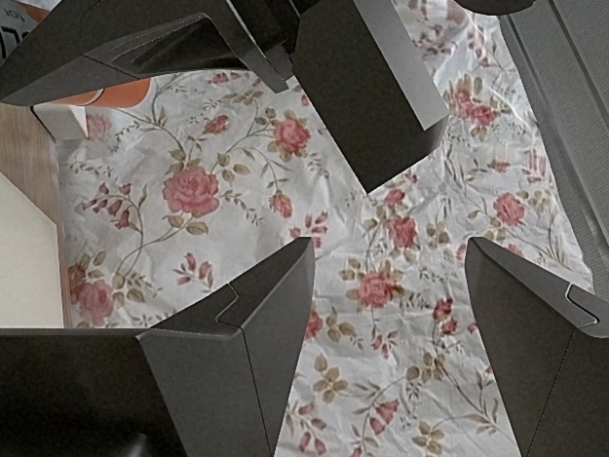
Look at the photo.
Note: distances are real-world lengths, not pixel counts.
- spatial distance point 335,97 to point 538,239: 74 centimeters
- point 242,289 depth: 8 centimeters
- point 41,206 distance from lens: 58 centimeters
- point 131,152 depth from viewpoint: 68 centimeters
- point 335,97 depth estimate: 9 centimeters
- range point 345,415 to point 242,289: 54 centimeters
- point 538,239 depth: 69 centimeters
- point 459,325 distance from viewpoint: 60 centimeters
